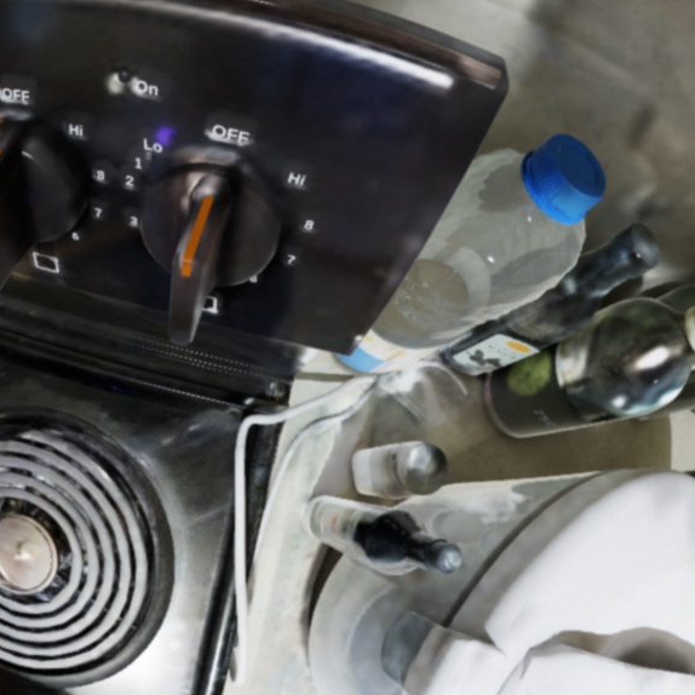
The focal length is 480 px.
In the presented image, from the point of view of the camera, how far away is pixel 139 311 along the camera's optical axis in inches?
10.93

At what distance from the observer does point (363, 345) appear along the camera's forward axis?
14.09 inches

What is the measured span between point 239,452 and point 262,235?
0.20m

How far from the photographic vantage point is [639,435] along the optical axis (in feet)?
1.76

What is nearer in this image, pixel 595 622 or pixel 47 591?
pixel 595 622

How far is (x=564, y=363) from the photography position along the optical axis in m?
0.36

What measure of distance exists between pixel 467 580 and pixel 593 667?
0.257ft

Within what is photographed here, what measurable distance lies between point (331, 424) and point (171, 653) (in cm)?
23.5

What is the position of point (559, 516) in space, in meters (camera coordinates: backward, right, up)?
(-0.211, 0.105, -0.083)

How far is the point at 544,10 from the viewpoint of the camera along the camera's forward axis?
16.7 centimetres

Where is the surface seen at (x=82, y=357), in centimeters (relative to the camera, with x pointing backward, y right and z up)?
(-31.6, -19.4, -1.1)

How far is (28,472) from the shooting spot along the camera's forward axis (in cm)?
28.6

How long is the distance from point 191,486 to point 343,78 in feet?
0.99

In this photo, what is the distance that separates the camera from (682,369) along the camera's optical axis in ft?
0.94

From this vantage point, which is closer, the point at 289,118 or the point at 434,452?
the point at 289,118

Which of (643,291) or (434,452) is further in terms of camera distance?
(643,291)

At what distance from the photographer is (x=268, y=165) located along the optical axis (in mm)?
136
